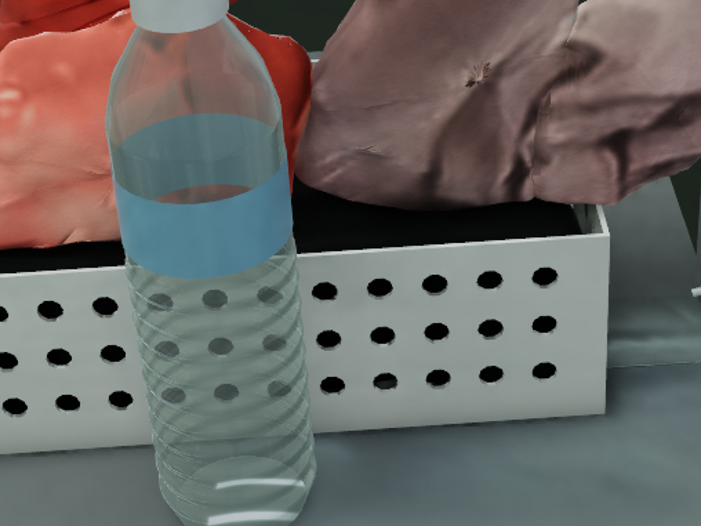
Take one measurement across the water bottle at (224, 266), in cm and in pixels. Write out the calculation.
Physical span ≈ 5.6 cm
Edge pixels: (127, 278), (296, 258)
Apparent span = √((296 − 127)² + (278 − 258)²) = 170 px
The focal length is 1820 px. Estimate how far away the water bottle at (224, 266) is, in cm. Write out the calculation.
Distance from the camera = focal length × physical span / apparent span = 1820 × 5.6 / 170 = 60.0 cm
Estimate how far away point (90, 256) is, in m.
0.666
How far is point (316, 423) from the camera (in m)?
0.693
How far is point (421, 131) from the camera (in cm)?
64.1
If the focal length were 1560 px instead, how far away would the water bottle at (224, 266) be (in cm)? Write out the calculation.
Distance from the camera = focal length × physical span / apparent span = 1560 × 5.6 / 170 = 51.4 cm
